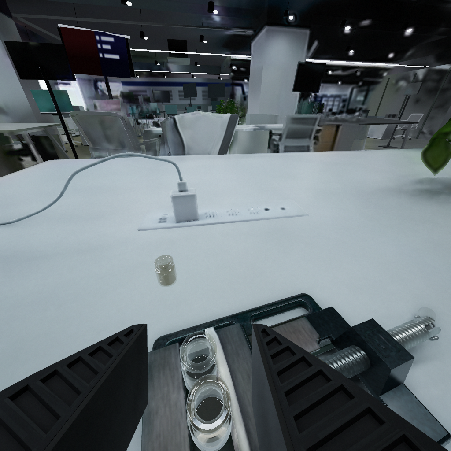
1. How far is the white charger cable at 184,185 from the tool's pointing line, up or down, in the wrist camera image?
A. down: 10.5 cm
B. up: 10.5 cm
B
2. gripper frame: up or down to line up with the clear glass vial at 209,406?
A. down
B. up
A
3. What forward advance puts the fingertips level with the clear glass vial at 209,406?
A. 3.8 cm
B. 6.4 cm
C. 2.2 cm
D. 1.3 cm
A
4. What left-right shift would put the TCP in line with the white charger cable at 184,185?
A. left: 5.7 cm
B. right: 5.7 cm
A
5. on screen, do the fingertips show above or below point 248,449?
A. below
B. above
B
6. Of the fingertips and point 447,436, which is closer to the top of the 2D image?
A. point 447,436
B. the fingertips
B
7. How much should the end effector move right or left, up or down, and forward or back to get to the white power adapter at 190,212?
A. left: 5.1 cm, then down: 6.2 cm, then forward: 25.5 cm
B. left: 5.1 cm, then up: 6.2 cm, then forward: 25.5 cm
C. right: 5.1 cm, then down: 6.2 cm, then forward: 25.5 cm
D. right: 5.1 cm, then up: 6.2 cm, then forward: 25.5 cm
B
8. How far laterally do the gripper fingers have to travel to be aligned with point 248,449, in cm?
right: 1.8 cm
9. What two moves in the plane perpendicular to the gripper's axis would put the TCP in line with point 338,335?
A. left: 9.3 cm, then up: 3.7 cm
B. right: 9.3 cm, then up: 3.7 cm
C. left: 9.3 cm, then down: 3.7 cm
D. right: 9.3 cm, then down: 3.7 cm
D
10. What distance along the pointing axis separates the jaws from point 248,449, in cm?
1.2 cm
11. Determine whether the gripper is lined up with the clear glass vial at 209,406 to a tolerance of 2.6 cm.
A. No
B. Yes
A
